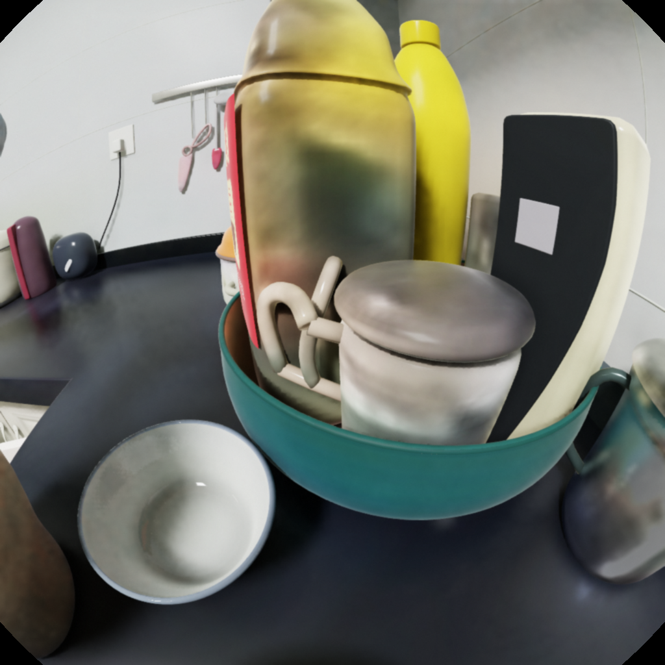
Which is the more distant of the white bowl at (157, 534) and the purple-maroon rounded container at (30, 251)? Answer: The purple-maroon rounded container, it's more distant.
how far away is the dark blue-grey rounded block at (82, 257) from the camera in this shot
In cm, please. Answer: I'd say 61.6 centimeters.
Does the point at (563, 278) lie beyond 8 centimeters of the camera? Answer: yes
